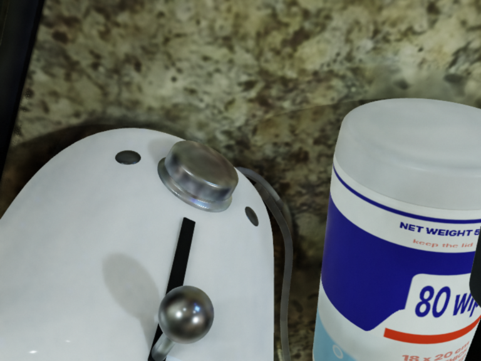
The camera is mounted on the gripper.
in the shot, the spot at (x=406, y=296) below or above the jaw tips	below
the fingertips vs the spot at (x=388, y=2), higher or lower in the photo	lower
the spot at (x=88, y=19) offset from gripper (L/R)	9 cm to the left
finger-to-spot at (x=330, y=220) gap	20 cm
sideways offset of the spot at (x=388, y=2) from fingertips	9 cm to the right
